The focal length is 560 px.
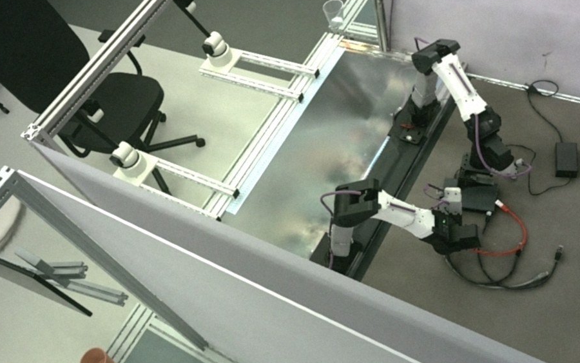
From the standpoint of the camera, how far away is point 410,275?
1.66 m

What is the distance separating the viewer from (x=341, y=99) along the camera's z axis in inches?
83.35

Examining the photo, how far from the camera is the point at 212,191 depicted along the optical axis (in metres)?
2.01

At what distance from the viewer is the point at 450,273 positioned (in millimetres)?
1633

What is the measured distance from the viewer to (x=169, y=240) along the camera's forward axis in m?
1.04

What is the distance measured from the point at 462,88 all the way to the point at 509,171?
287mm

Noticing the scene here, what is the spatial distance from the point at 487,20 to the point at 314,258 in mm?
969

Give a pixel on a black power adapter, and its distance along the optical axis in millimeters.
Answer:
(566, 159), 1703 millimeters

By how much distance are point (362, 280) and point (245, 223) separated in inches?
18.14

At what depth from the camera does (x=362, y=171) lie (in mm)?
1910

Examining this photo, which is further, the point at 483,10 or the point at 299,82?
the point at 299,82

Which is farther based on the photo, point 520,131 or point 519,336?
point 520,131

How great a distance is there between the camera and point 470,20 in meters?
1.90

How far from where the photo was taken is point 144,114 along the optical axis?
275.7 centimetres

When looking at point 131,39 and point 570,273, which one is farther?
point 570,273

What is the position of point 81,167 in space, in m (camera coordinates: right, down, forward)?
(-0.349, -0.024, 0.929)

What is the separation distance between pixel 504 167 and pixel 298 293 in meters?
0.92

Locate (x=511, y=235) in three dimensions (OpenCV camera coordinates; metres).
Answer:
(0.652, 0.158, 1.653)
